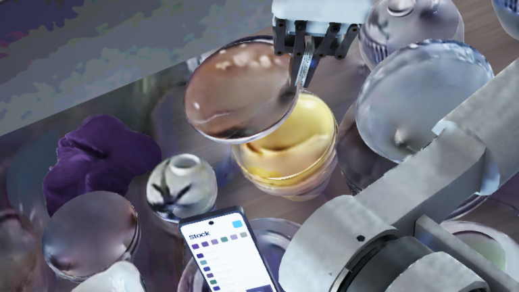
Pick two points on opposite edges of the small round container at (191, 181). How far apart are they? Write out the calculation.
Physical size ≈ 9.4 cm
Edge pixels: (147, 200), (214, 174)
Size in the image = √((214 − 147)² + (200 − 174)²) = 72 px
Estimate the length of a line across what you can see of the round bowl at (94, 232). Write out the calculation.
Physical size ≈ 13.5 cm
Edge pixels: (42, 253), (138, 216)
Size in the image = √((138 − 42)² + (253 − 216)²) = 103 px
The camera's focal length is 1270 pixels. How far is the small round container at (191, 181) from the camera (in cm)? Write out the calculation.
Depth = focal length × physical size ÷ size in the image = 1270 × 9.4 ÷ 72 = 165.8 cm
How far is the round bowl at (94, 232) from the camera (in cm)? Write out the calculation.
Depth = focal length × physical size ÷ size in the image = 1270 × 13.5 ÷ 103 = 166.5 cm
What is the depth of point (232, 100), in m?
1.399
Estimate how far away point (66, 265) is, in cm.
165.2
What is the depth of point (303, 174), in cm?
157.8
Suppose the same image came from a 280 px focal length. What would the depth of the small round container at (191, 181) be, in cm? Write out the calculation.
Depth = focal length × physical size ÷ size in the image = 280 × 9.4 ÷ 72 = 36.6 cm
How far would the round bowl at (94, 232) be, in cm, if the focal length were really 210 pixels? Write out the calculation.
Depth = focal length × physical size ÷ size in the image = 210 × 13.5 ÷ 103 = 27.5 cm
